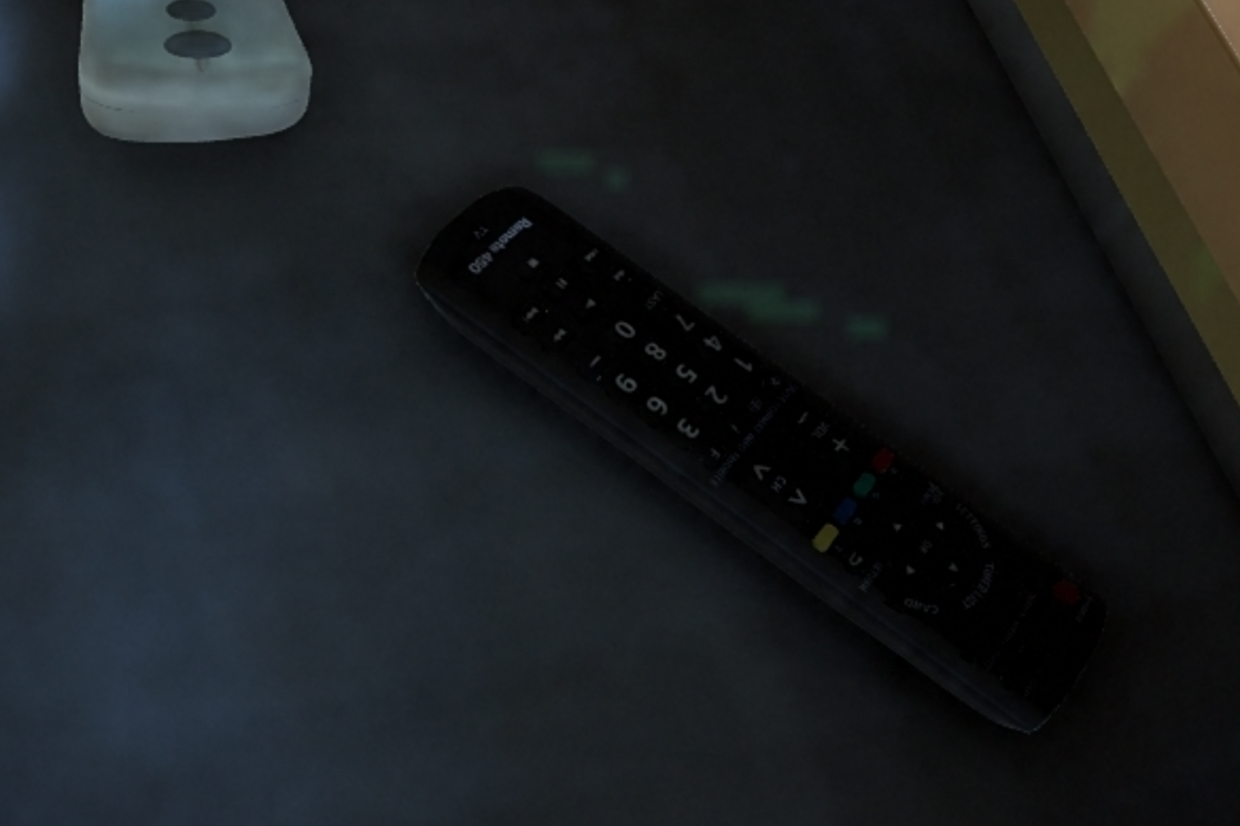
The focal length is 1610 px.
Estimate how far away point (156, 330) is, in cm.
44.0
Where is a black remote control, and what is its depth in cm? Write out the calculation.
Position in the image: (776, 429)
Endpoints: (443, 227), (1078, 681)
Size in the image = sqrt((1078 - 443)^2 + (681 - 227)^2) = 781 px
Actual size: about 21.4 cm
Depth = focal length * actual size / size in the image = 1610 * 21.4 / 781 = 44.1 cm
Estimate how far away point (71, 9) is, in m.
0.489
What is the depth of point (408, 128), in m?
0.498
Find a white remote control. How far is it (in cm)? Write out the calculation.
Position in the image: (170, 26)
Endpoints: (83, 25), (292, 22)
Size in the image = sqrt((292 - 83)^2 + (25 - 22)^2) = 209 px
Actual size: about 5.5 cm
Depth = focal length * actual size / size in the image = 1610 * 5.5 / 209 = 42.4 cm
